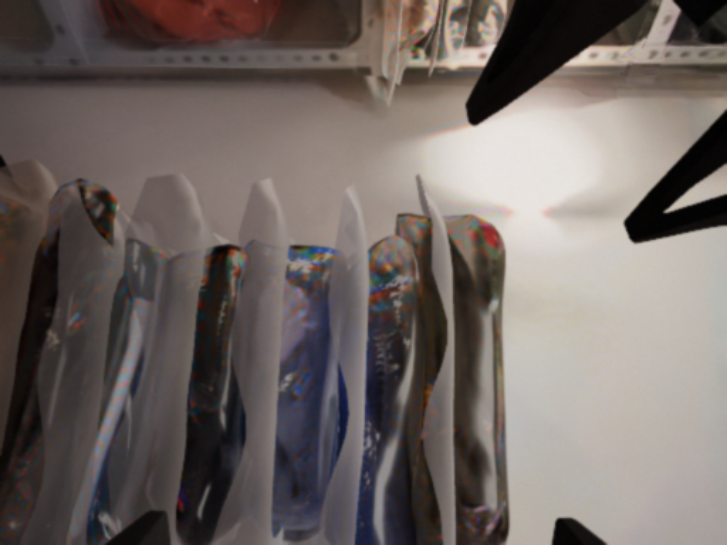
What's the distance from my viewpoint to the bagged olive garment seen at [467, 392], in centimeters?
29.3 cm.
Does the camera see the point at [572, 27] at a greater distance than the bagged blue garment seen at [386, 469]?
No.
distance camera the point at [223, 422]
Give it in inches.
11.5 in.
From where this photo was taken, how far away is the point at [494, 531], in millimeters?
280 mm.
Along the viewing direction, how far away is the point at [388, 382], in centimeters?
28.5 cm.
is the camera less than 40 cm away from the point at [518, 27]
Yes.
